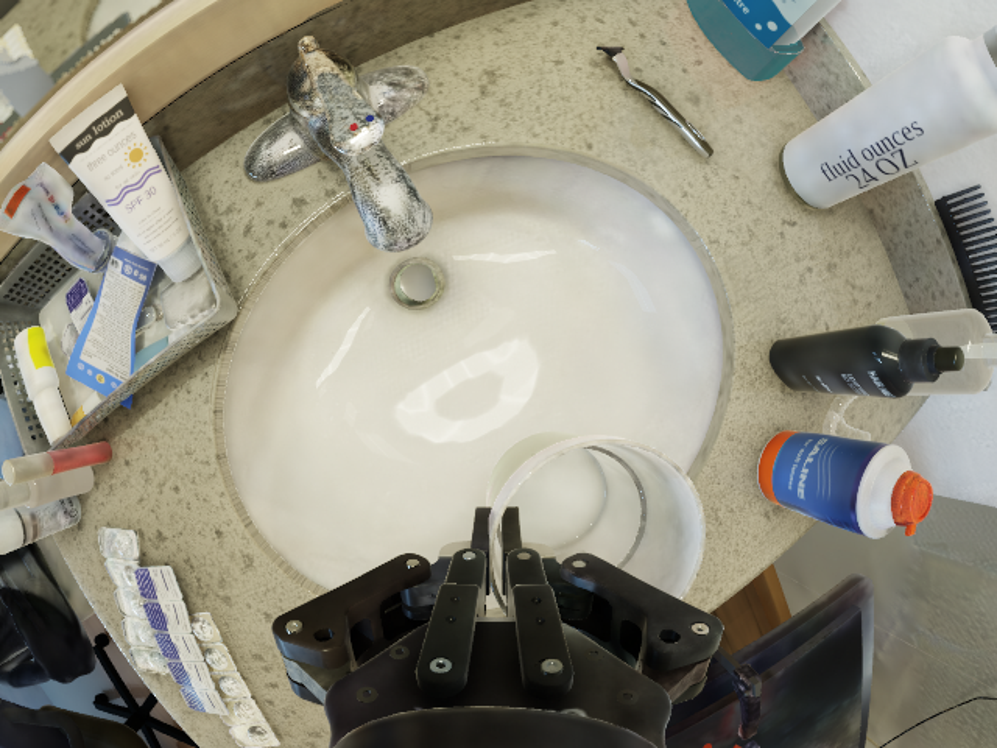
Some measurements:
Give the horizontal offset in the image from the fingertips to the bottle @ 826,482. Measure in cm. Use a full sentence.

Relative to the jaws, the side-to-side position of the bottle @ 826,482 is 22.4 cm to the right.

Estimate how far from the lens the white squeeze tube @ 103,134 is. Measure in cm. Use a full sentence.

The white squeeze tube @ 103,134 appears at a camera distance of 19.3 cm.

Give me the in-plane correction for aiming the gripper at the white squeeze tube @ 103,134. Measure in cm. Use a full sentence.

The end effector points straight at the white squeeze tube @ 103,134 after shifting 24.7 cm to the left and 21.4 cm up.

How far to go forward till I'm level with the bottle @ 826,482 (cm)? Use a full sentence.

Only counting the approach direction, the bottle @ 826,482 is forward of the fingertip plane by 6.0 cm.

